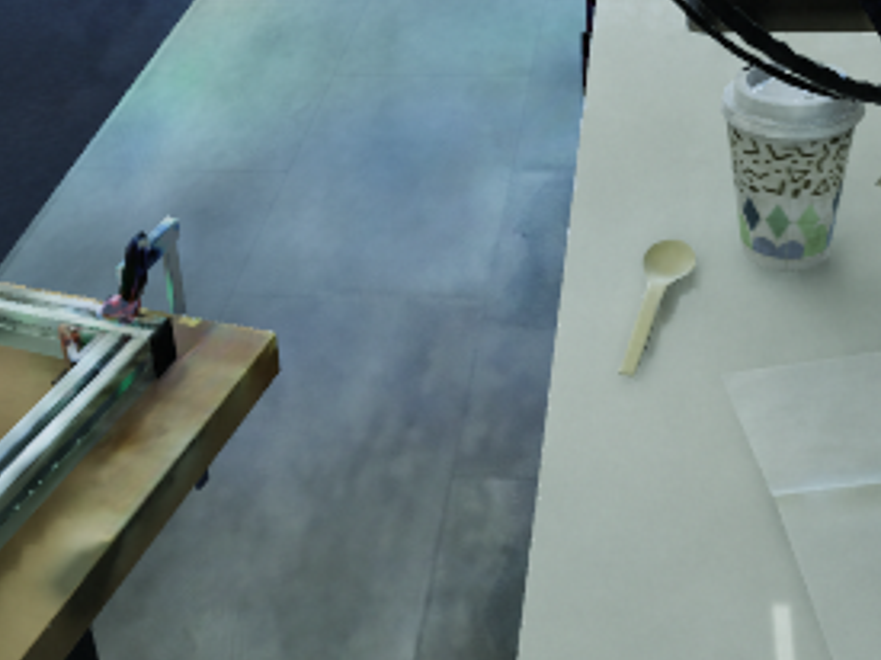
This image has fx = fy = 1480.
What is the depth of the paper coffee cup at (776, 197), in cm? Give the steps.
True size ≈ 6.5 cm
Opposite edges: (737, 196), (838, 201)
Size in pixels = √((838 − 737)² + (201 − 196)²) = 101 px
Depth = focal length × true size ÷ size in pixels = 1480 × 6.5 ÷ 101 = 95.2 cm
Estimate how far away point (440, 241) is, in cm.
272.8
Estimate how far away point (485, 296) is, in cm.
255.7
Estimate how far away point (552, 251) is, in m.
2.667
